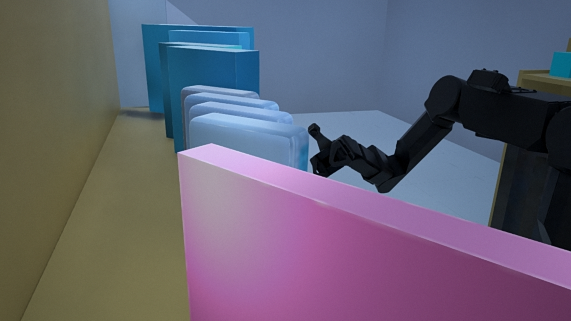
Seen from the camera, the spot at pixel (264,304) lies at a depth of 0.211 m.
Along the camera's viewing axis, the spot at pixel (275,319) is 0.208 m out.
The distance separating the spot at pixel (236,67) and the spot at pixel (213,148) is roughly 0.395 m.
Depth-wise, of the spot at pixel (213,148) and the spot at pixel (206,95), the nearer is the spot at pixel (213,148).
